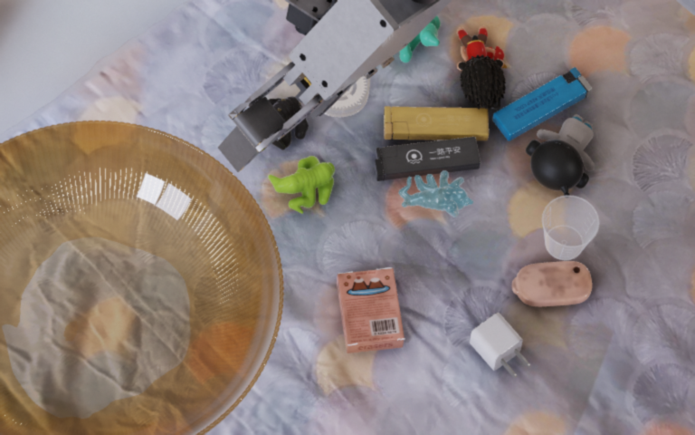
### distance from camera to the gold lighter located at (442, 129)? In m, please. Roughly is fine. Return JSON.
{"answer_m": 1.9}

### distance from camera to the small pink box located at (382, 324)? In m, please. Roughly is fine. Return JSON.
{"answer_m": 1.8}

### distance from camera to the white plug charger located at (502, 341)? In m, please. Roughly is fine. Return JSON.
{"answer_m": 1.8}

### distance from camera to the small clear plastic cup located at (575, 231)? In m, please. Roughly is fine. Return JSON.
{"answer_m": 1.8}

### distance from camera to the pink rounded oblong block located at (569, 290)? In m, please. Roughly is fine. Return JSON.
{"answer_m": 1.8}

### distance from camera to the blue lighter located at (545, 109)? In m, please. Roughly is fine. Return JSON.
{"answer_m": 1.9}

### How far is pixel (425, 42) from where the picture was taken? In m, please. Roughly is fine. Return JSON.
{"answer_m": 1.9}

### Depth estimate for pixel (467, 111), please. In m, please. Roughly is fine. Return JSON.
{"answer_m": 1.9}

